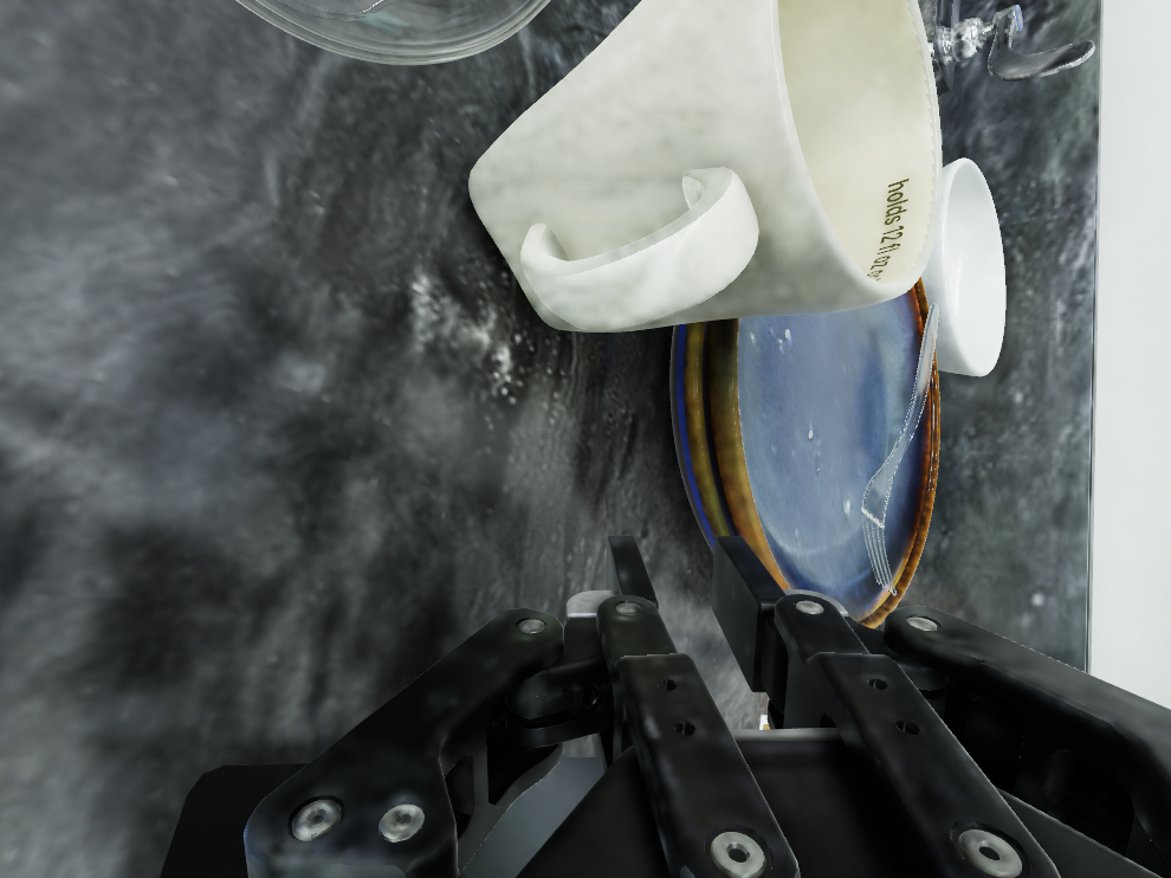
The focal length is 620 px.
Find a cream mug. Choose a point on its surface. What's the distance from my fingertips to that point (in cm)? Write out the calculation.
Where the fingertips would meet: at (674, 573), depth ≈ 16.4 cm
Cream mug: at (767, 64), depth ≈ 11.0 cm
Forward = object depth - fingertip depth = 11.0 - 16.4 = -5.4 cm
Right of the fingertips ≈ 0.7 cm
Down from the fingertips ≈ -10.3 cm
Straight-line distance = √(forward² + right² + down²) = √((-5.4)² + 0.7² + (-10.3)²) = 11.7 cm
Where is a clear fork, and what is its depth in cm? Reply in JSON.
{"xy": [874, 495], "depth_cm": 32.6}
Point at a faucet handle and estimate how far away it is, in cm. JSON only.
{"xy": [1037, 64], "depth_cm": 39.2}
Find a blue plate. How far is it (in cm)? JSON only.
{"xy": [684, 413], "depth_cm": 23.4}
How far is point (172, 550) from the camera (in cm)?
13.9
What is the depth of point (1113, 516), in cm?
37.7
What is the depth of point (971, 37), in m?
0.459
